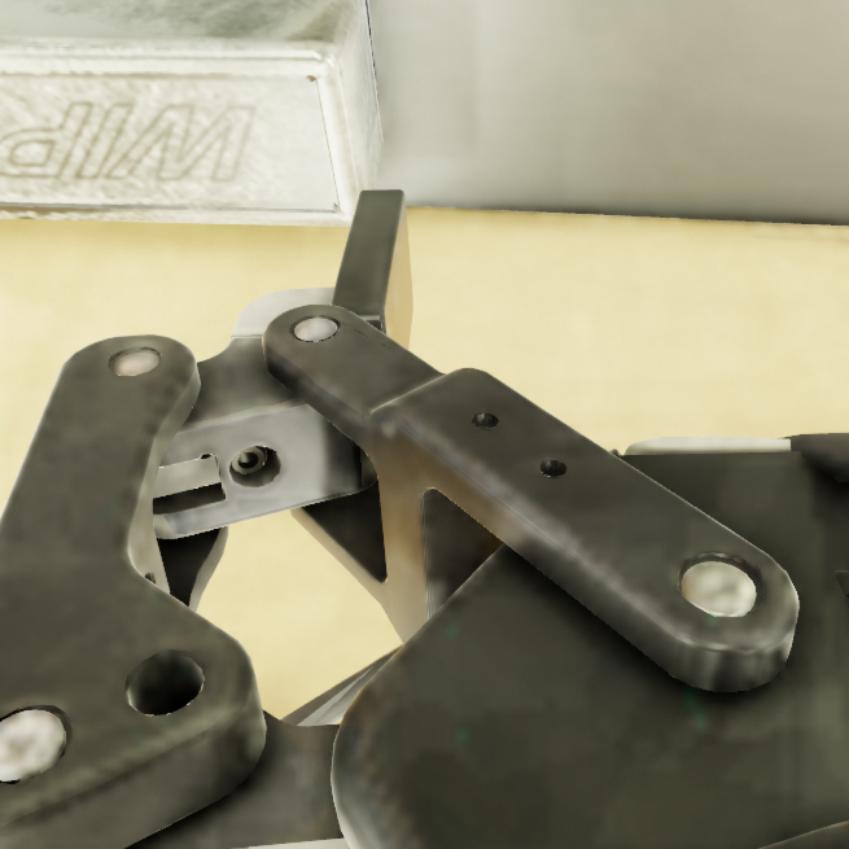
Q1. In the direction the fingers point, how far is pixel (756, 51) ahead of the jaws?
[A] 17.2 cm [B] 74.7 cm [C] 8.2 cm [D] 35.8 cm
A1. [C] 8.2 cm

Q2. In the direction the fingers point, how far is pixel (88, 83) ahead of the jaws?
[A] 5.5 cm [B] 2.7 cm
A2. [A] 5.5 cm

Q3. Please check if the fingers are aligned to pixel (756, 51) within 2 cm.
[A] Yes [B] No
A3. [B] No

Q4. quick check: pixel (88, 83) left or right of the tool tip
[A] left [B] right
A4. [A] left

